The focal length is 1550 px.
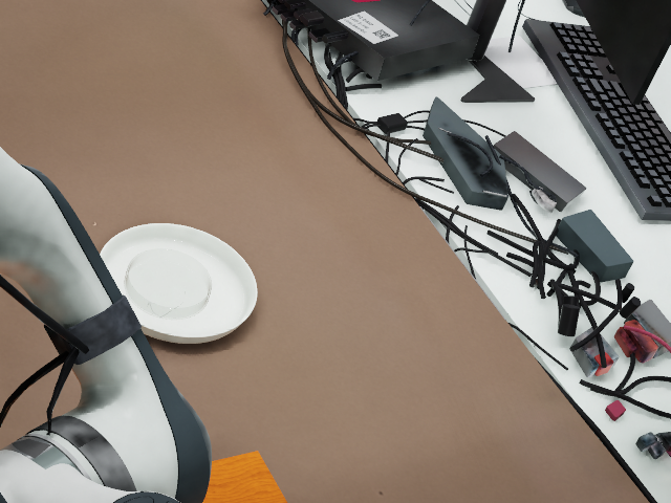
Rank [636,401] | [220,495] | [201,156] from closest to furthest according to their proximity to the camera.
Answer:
[220,495] → [636,401] → [201,156]

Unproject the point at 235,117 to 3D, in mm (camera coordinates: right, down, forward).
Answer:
(-132, -176, 2053)

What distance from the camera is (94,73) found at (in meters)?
2.040

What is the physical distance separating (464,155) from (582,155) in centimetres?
21.6

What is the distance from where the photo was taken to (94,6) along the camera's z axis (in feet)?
7.064

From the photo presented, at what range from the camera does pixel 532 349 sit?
6.185 ft

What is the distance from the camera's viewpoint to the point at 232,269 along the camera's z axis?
182.3cm

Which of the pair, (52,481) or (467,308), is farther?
(467,308)

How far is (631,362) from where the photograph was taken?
189.9 cm

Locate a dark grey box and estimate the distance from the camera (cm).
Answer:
[594, 245], 201.7 cm

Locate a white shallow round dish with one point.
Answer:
(156, 291)

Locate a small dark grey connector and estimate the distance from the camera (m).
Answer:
[657, 439], 1.813 m

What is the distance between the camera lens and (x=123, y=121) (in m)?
1.983

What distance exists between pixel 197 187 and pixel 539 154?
51.0cm

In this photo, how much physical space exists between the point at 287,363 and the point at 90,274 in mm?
769

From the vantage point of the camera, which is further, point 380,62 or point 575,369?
point 380,62

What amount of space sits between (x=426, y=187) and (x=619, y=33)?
0.354m

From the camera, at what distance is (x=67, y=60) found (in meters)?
2.045

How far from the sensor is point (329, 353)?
5.812 feet

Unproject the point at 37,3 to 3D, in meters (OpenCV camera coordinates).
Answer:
(-0.407, -0.338, 2.121)
